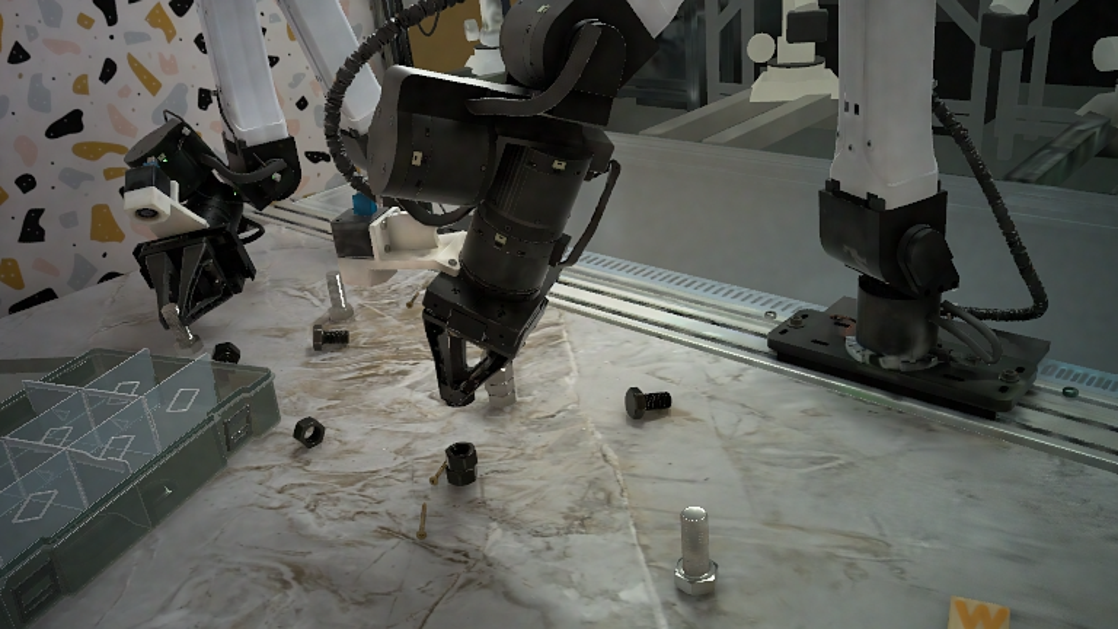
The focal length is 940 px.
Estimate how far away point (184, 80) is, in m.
1.24
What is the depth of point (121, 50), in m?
1.17
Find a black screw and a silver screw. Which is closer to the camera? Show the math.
Black screw: pixel (636, 409), depth: about 72.2 cm
Silver screw: pixel (188, 348), depth: about 87.6 cm
Depths: 72.2 < 87.6
Closer: black screw
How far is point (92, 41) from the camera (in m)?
1.15
